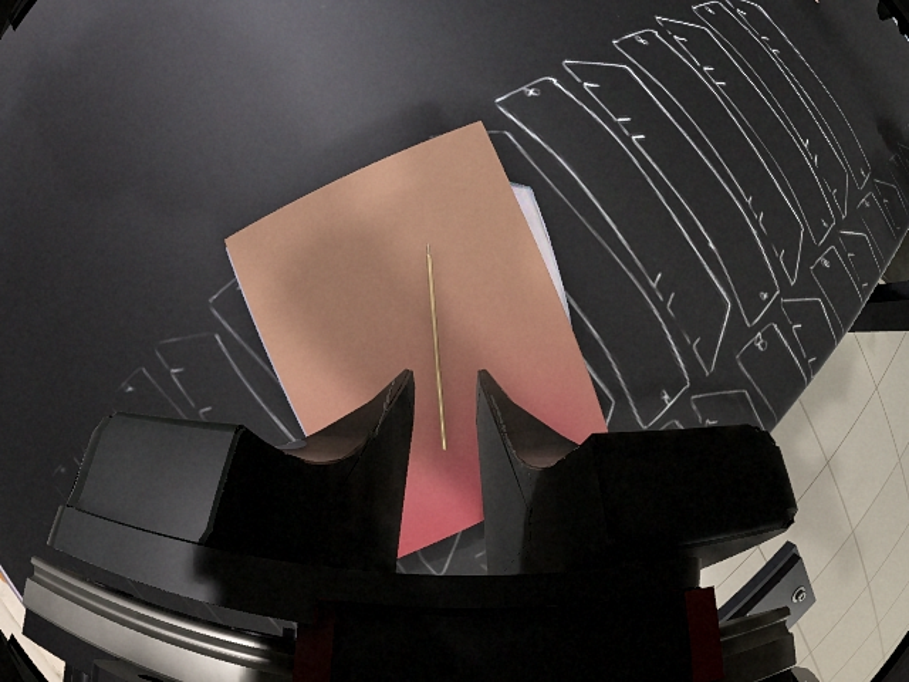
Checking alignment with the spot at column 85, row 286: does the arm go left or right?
Going by the photo, left.
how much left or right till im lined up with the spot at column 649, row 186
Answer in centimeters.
About 13.4cm to the right.
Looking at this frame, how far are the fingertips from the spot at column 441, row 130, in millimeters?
183mm, roughly.
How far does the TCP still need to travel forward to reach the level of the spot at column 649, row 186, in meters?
I'd say 0.166m.
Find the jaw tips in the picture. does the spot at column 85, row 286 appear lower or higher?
In the picture, the spot at column 85, row 286 appears higher than the jaw tips.
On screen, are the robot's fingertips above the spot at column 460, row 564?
Yes.
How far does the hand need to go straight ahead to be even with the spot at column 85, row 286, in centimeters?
Around 9.9cm forward.
